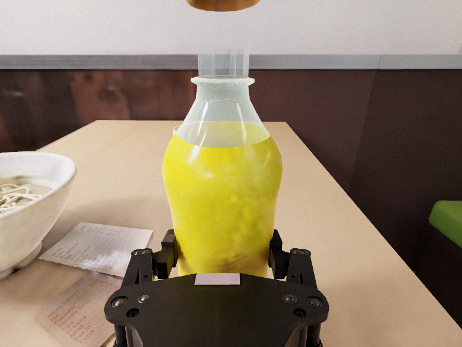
Compute the distance between the fingertips and the white paper slip @ (82, 247).
Options: 501 millimetres | 243 millimetres | 349 millimetres | 169 millimetres
243 millimetres

